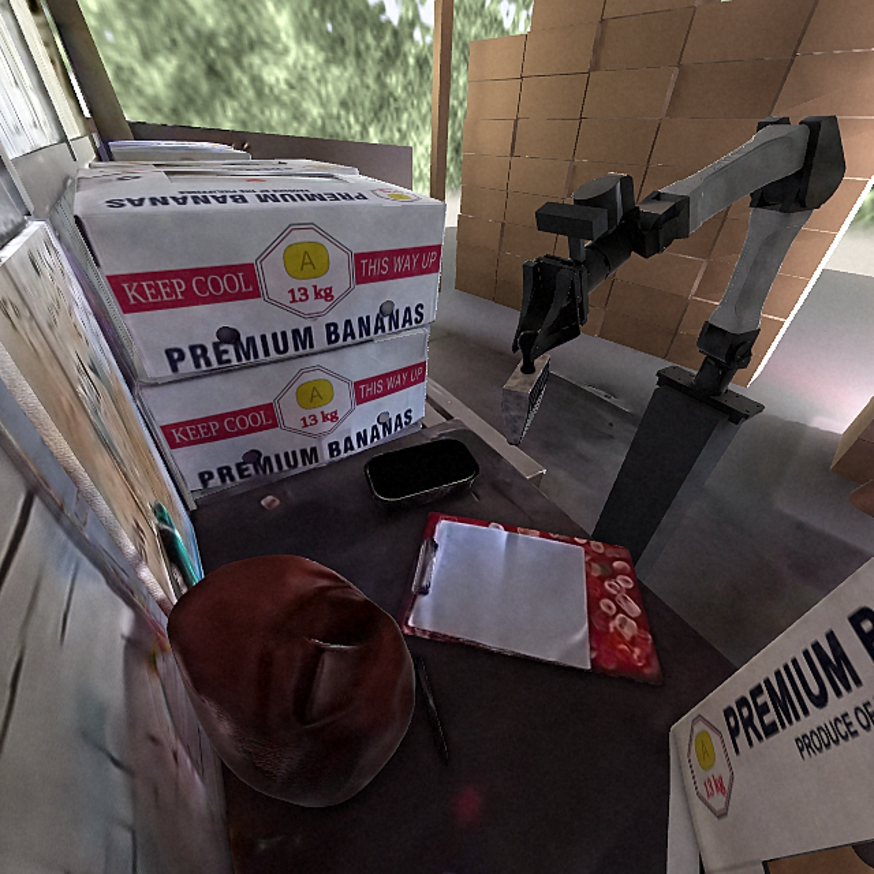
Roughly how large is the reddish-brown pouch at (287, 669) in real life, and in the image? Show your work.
True size ≈ 25.7 cm
Edges: (199, 581), (383, 765)
Apparent size = √((383 - 199)² + (765 - 581)²) = 260 px
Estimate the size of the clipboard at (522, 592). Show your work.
True size ≈ 35.5 cm
Edges: (411, 570), (647, 617)
Apparent size = √((647 - 411)² + (617 - 570)²) = 241 px
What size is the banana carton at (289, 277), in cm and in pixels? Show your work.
True size ≈ 50.6 cm
Edges: (99, 275), (439, 279)
Apparent size = √((439 - 99)² + (279 - 275)²) = 340 px
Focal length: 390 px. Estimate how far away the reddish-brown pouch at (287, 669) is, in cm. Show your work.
Depth = focal length · true size / apparent size = 390 · 25.7 / 260 = 38.5 cm
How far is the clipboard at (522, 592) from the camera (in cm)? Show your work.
Depth = focal length · true size / apparent size = 390 · 35.5 / 241 = 57.4 cm
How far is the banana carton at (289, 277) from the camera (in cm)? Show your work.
Depth = focal length · true size / apparent size = 390 · 50.6 / 340 = 58.0 cm
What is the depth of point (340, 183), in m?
0.672
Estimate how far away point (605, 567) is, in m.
0.640
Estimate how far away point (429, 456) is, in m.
0.831
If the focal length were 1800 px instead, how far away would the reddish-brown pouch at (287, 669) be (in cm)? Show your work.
Depth = focal length · true size / apparent size = 1800 · 25.7 / 260 = 177.9 cm
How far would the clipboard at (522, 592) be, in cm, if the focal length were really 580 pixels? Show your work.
Depth = focal length · true size / apparent size = 580 · 35.5 / 241 = 85.4 cm
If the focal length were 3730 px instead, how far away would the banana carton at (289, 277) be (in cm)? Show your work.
Depth = focal length · true size / apparent size = 3730 · 50.6 / 340 = 555.1 cm
